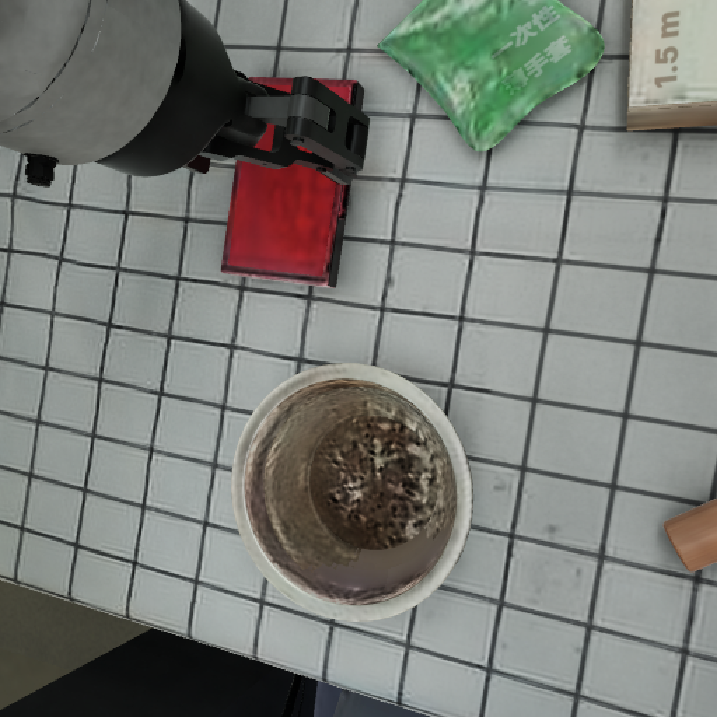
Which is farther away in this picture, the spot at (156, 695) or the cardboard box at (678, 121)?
spot at (156, 695)

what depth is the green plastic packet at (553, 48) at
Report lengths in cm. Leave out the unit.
39.8

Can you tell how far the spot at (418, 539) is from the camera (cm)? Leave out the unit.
41.9

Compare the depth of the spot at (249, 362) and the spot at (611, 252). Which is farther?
spot at (249, 362)

